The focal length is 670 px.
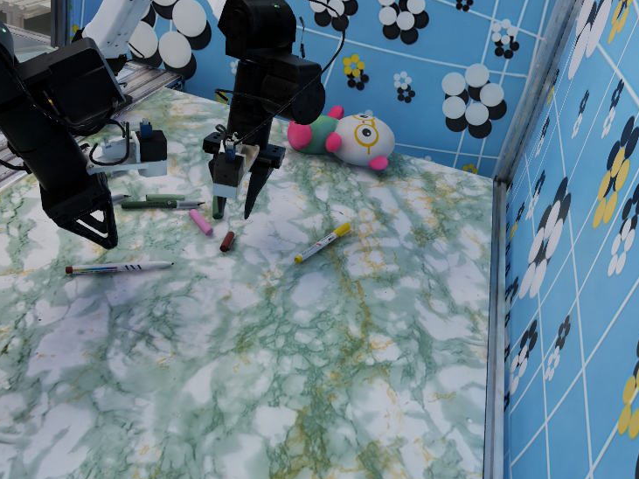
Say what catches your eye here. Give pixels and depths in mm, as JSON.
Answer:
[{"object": "dark green pen", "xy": [138, 204], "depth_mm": 973}, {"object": "white pen", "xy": [72, 270], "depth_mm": 816}, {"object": "plush toy", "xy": [371, 139], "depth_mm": 1224}]

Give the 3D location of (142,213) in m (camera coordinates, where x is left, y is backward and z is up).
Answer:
(0.257, -0.970, 0.037)

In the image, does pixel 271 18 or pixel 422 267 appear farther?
pixel 422 267

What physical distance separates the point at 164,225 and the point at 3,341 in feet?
0.990

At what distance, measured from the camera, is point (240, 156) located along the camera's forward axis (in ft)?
2.628

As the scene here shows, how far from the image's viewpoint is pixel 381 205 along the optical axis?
1.142 metres

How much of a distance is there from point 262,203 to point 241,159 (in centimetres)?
27.2

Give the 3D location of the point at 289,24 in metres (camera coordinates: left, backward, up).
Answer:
(0.037, -0.829, 0.265)

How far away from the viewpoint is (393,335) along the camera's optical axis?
84.5 centimetres

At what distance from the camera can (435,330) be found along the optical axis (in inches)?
34.27

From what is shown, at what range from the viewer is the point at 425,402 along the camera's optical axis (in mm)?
752

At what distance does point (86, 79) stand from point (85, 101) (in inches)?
0.89

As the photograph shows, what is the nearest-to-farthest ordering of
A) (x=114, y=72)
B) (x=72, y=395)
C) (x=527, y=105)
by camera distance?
1. (x=72, y=395)
2. (x=114, y=72)
3. (x=527, y=105)

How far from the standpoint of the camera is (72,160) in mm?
718

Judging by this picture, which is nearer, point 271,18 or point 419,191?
point 271,18

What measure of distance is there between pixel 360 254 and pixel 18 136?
499 millimetres

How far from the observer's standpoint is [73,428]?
0.627 m

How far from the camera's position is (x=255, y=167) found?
2.828 ft
